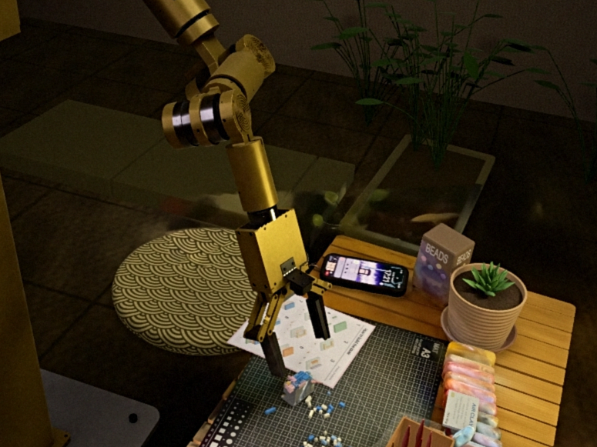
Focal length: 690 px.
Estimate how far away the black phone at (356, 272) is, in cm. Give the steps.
Real span: about 19.0 cm
Opposite edges: (310, 264), (407, 282)
Span in pixels = sqrt((407 - 310)^2 + (282 - 264)^2) = 99 px
Distance from the camera = focal length * real span / span in pixels = 690 * 19.0 / 99 = 132.4 cm
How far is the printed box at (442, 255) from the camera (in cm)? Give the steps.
Real span: about 13.0 cm
Opposite edges: (423, 291), (455, 231)
Span in pixels = sqrt((455 - 423)^2 + (291 - 231)^2) = 68 px
Distance from the camera = focal length * real span / span in pixels = 690 * 13.0 / 68 = 131.9 cm
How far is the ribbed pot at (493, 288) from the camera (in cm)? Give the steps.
Real span: about 11.5 cm
Opposite edges: (449, 294), (519, 314)
Span in pixels = sqrt((519 - 449)^2 + (314 - 294)^2) = 73 px
Distance from the camera = focal length * real span / span in pixels = 690 * 11.5 / 73 = 108.7 cm
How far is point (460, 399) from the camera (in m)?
1.033
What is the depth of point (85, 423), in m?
1.317
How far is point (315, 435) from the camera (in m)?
1.009
